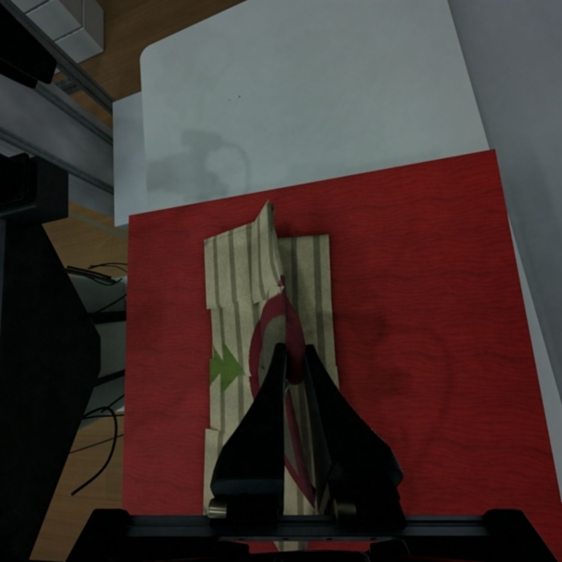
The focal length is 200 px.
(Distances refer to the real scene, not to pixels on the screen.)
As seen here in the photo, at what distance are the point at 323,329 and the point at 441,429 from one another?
5.60 inches

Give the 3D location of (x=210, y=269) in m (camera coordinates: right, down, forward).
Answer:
(-0.086, -0.014, 0.242)

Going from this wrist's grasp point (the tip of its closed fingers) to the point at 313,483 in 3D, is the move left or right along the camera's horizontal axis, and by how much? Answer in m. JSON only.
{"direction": "right", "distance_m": 0.024}

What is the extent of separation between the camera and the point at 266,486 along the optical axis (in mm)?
63

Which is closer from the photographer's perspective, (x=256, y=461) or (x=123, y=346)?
(x=256, y=461)

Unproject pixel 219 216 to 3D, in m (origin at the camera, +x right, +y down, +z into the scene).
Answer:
(-0.082, -0.085, 0.264)

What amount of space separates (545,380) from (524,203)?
0.23 meters

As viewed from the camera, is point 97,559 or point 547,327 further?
point 547,327

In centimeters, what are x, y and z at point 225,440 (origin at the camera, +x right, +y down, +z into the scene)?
(-6.0, 17.4, 21.8)

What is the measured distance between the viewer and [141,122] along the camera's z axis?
3.071 feet

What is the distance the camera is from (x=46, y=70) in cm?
16.1

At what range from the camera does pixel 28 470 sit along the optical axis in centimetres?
32.4

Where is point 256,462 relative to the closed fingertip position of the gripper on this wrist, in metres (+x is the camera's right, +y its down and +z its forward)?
(-0.017, 0.009, -0.072)

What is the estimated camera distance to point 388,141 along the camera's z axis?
32.6 centimetres

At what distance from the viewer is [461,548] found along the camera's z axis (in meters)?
0.07

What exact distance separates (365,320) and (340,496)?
0.16 m

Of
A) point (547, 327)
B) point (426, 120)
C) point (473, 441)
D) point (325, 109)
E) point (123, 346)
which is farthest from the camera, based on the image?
point (123, 346)

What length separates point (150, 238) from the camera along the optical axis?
284mm

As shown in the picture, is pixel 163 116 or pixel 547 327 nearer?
pixel 547 327

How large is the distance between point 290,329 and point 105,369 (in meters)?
0.71

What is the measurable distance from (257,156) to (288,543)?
50.6 cm

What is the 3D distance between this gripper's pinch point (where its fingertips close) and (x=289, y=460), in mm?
108

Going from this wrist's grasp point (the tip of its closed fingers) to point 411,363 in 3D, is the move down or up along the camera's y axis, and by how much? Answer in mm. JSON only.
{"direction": "down", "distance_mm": 34}

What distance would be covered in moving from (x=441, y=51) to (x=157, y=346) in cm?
62.5

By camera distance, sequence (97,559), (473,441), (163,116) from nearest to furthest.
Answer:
(97,559) → (473,441) → (163,116)

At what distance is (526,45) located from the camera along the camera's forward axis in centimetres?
24.1

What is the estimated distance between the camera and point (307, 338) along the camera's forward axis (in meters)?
0.22
